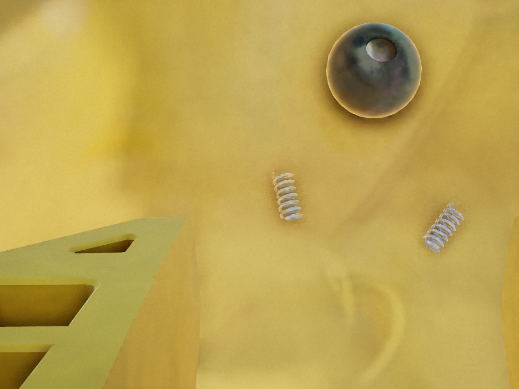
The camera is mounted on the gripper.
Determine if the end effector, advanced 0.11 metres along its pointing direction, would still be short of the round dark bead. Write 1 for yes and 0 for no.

0

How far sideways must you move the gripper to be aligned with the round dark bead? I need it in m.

0.009 metres to the right

